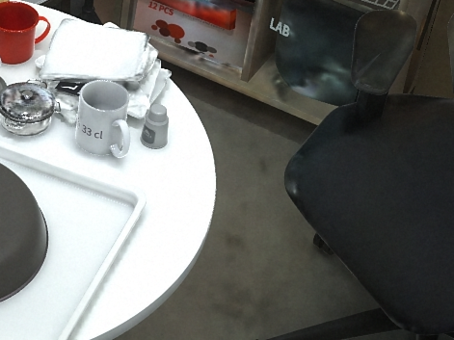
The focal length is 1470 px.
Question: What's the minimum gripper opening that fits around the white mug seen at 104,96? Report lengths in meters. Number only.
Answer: 0.08

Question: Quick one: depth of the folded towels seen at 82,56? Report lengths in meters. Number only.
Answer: 2.54

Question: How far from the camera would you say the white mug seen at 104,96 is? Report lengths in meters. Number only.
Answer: 2.47

